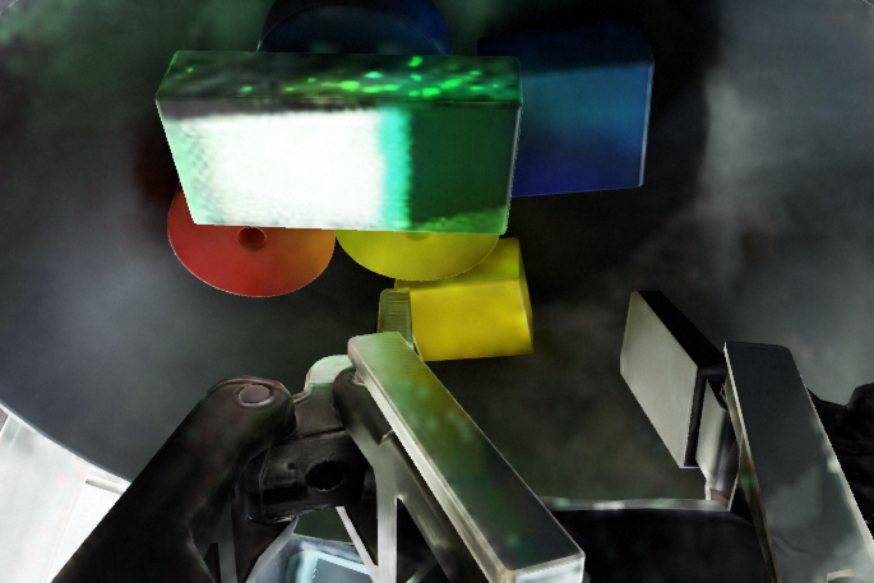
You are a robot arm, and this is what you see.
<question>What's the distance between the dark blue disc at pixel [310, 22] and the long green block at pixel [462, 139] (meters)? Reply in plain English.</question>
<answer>Estimated: 0.032 meters.</answer>
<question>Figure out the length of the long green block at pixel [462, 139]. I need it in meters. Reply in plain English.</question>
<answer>It measures roughly 0.060 meters.</answer>
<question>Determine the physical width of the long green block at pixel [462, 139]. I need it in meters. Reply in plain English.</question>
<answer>0.032 meters</answer>
